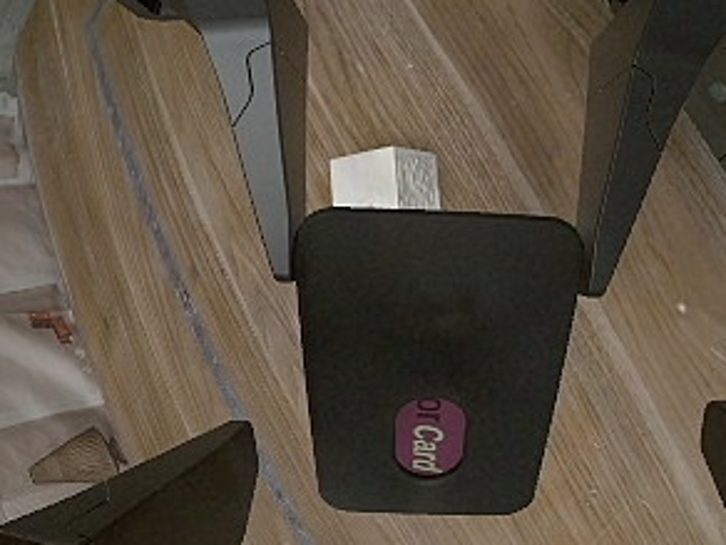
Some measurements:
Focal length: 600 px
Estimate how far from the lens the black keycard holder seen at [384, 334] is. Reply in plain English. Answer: Along the camera's viewing axis, the black keycard holder seen at [384, 334] is 140 millimeters out.
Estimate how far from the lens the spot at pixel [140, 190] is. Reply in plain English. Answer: Along the camera's viewing axis, the spot at pixel [140, 190] is 650 millimeters out.
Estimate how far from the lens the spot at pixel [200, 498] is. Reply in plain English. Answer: Along the camera's viewing axis, the spot at pixel [200, 498] is 84 millimeters out.
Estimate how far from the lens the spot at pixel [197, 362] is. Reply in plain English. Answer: Along the camera's viewing axis, the spot at pixel [197, 362] is 605 millimeters out.
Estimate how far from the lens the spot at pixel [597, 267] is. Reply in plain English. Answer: Along the camera's viewing axis, the spot at pixel [597, 267] is 122 millimeters out.
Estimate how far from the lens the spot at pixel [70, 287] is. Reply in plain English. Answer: Along the camera's viewing axis, the spot at pixel [70, 287] is 786 millimeters out.
